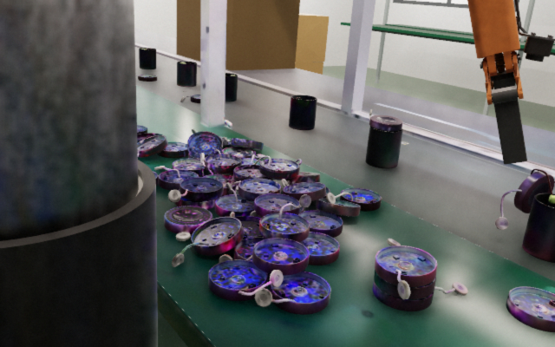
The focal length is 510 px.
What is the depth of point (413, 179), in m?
0.906
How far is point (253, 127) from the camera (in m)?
1.170
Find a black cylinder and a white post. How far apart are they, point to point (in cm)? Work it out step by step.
Black cylinder: at (306, 121), depth ≈ 117.0 cm
White post: at (215, 92), depth ≈ 109.7 cm
Difference in the image plane ≈ 20.9 cm
Depth difference = 117.0 - 109.7 = 7.3 cm
Straight-line distance = √(difference in the image plane² + depth difference²) = √(20.9² + 7.3²) = 22.1 cm
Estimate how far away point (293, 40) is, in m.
2.059
